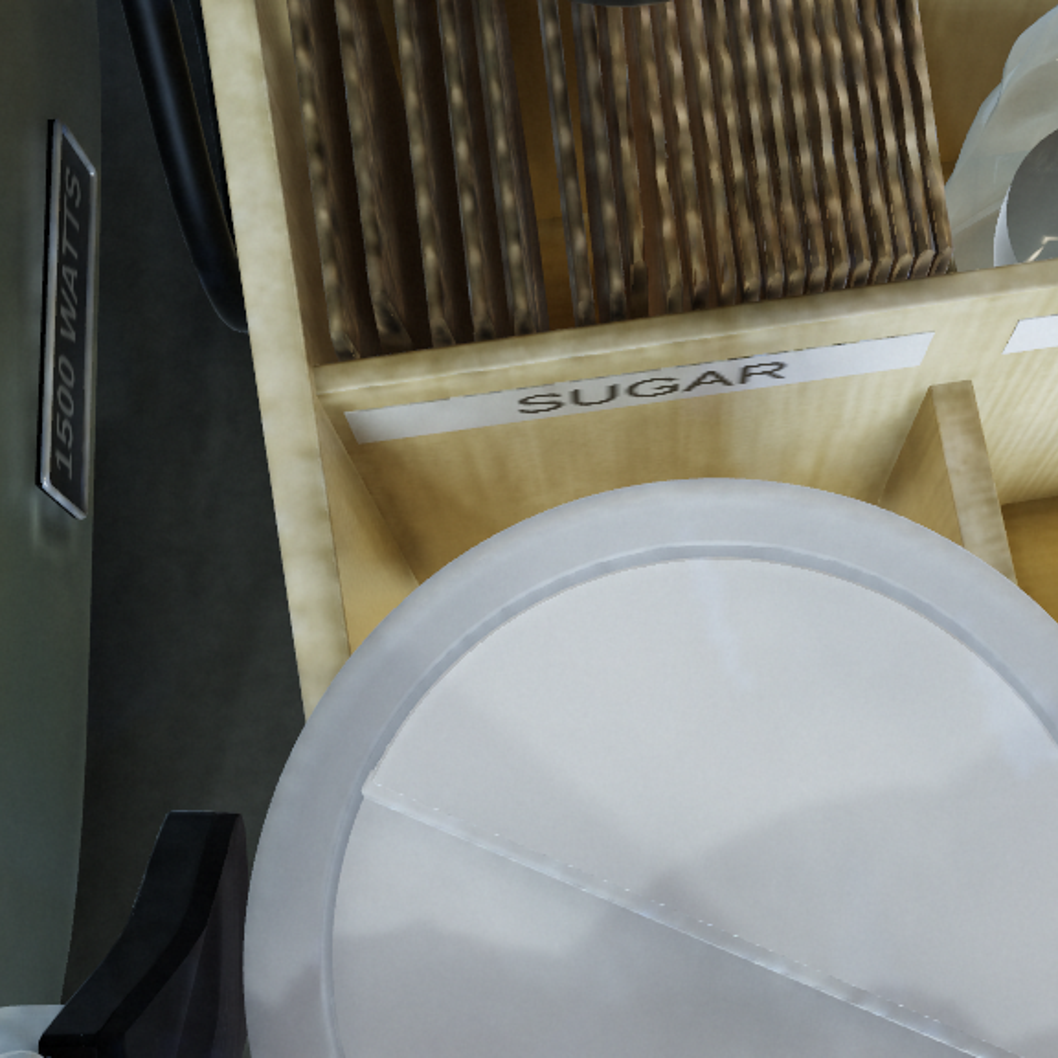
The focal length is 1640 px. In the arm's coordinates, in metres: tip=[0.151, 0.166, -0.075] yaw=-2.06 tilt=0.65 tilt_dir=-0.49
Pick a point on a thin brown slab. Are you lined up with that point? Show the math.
Thin brown slab: pixel (583, 291)
Going straight down, the gripper lands at: (684, 822)
Error right in the picture ≈ -0.013 m
Error up in the picture ≈ 0.073 m
Picture right, in the arm's axes = (cos(yaw), sin(yaw)) = (cos(-2.06), sin(-2.06)) = (-0.470, -0.883)
Picture up, in the arm's axes = (-sin(yaw), cos(yaw)) = (0.883, -0.470)
Move = error right · picture right + error up · picture up = -0.013 · (-0.470, -0.883) + 0.073 · (0.883, -0.470) = (0.071, -0.023) m
New position = tip + move = (0.151, 0.166) + (0.071, -0.023) = (0.222, 0.143) m
Length of the move = √(0.071² + (-0.023)²) = 0.075 m
Lined up (within 0.02 m)? 0.075 ≥ 0.02, so no
